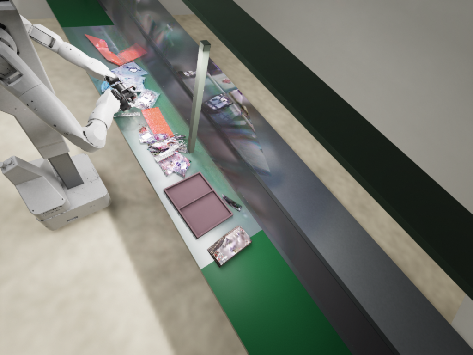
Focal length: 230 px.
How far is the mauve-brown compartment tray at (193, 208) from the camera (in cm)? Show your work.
True size ≈ 40.4 cm
Edges: (182, 179), (215, 226)
Apparent size = √((215 - 182)² + (226 - 179)²) = 57 px
Distance = focal length · true size / apparent size = 230 · 40.4 / 57 = 163.0 cm
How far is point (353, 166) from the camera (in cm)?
85.4
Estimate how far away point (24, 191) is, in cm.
161.2
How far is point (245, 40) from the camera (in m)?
1.174
